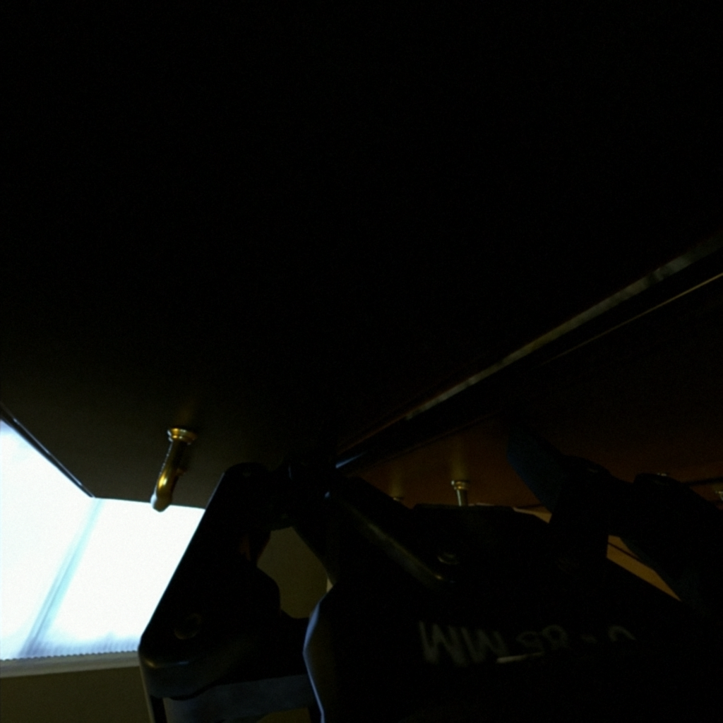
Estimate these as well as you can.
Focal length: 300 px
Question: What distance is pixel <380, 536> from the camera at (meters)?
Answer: 0.072

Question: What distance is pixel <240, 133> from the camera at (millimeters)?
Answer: 52

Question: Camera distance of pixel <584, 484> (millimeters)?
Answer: 99

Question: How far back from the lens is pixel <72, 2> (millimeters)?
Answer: 41

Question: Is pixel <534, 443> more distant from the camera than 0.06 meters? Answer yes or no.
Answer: Yes.

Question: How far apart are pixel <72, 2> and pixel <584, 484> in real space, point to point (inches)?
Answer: 6.0

